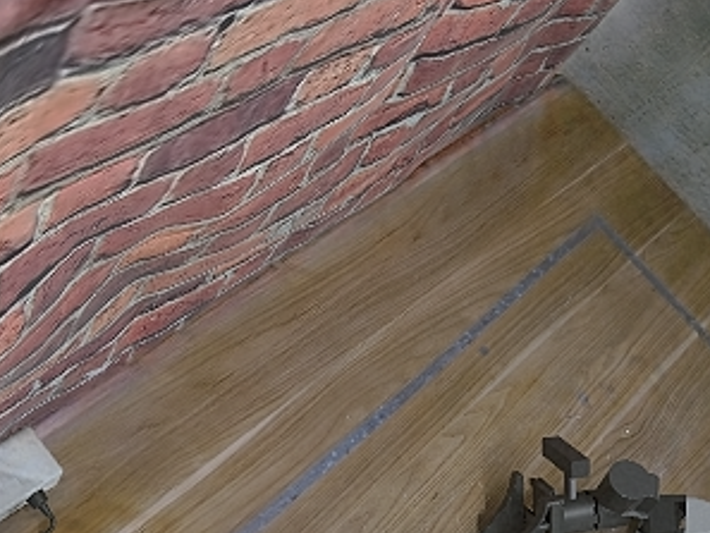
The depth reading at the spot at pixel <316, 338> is 1.52 metres.
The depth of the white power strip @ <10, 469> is 1.18 metres.
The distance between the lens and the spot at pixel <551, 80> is 2.05 metres.
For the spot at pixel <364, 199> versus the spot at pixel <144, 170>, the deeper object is the spot at pixel <364, 199>.
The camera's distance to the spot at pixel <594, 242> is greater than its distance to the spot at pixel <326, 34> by 0.99 metres.
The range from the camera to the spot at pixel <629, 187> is 2.01 metres.
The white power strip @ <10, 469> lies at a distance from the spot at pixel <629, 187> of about 1.29 metres.
